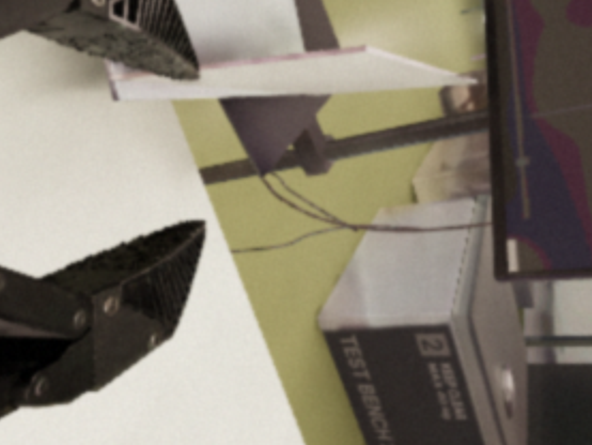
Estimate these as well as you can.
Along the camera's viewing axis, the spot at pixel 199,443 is 67 centimeters out.
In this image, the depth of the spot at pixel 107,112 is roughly 58 centimeters.
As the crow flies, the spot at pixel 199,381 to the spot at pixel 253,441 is 15 centimeters.
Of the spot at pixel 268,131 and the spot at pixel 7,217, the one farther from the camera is the spot at pixel 268,131.
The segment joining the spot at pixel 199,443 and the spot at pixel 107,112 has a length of 42 centimeters.
